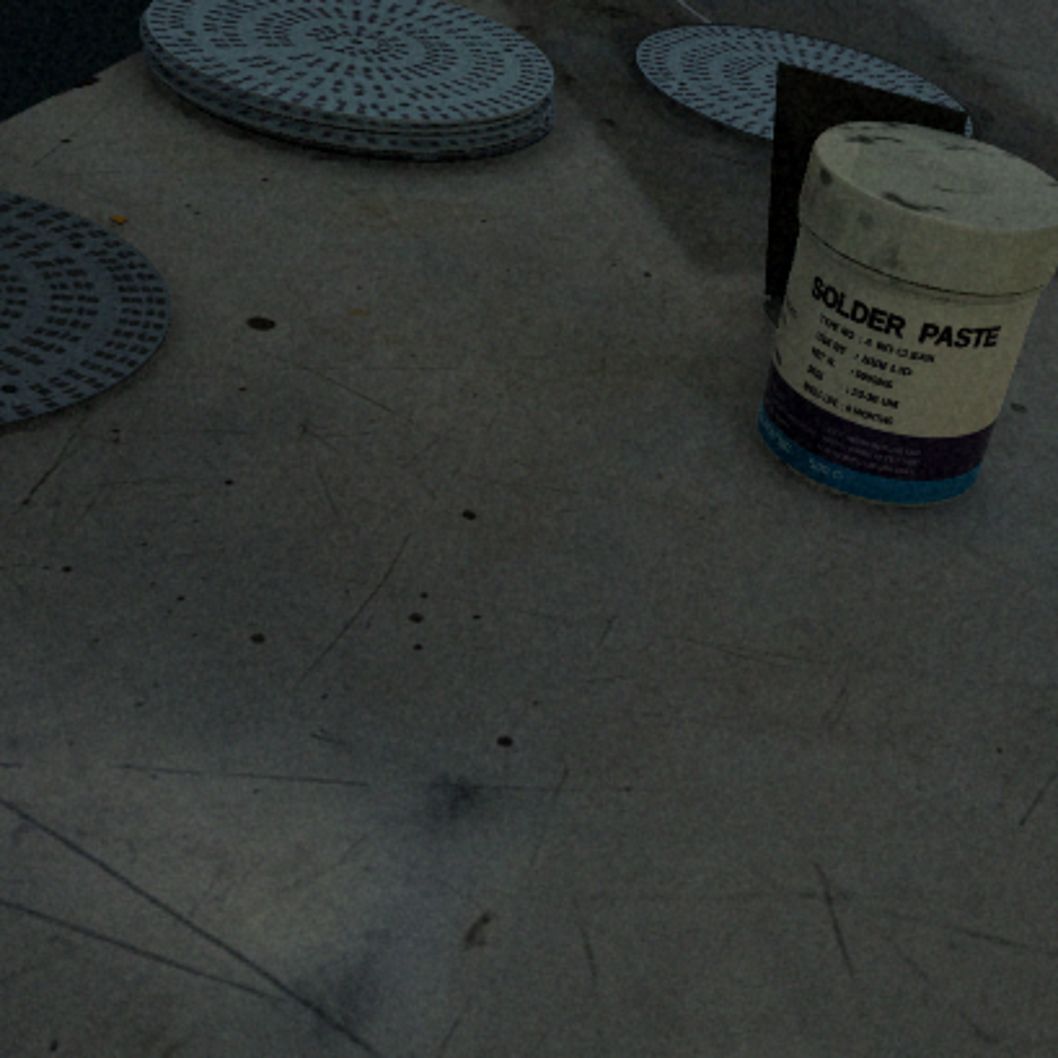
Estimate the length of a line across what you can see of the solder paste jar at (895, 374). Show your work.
Real size ≈ 5.6 cm
Edges: (774, 343), (1003, 403)
Size in the image = √((1003 - 774)² + (403 - 343)²) = 237 px
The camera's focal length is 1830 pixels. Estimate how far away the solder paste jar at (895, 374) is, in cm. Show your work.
Distance from the camera = focal length × real size / size in the image = 1830 × 5.6 / 237 = 43.2 cm
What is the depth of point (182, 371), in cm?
42.1
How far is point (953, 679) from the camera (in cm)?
38.1
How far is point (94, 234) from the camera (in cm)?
46.4
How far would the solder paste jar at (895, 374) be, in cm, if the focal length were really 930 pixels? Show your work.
Distance from the camera = focal length × real size / size in the image = 930 × 5.6 / 237 = 22.0 cm
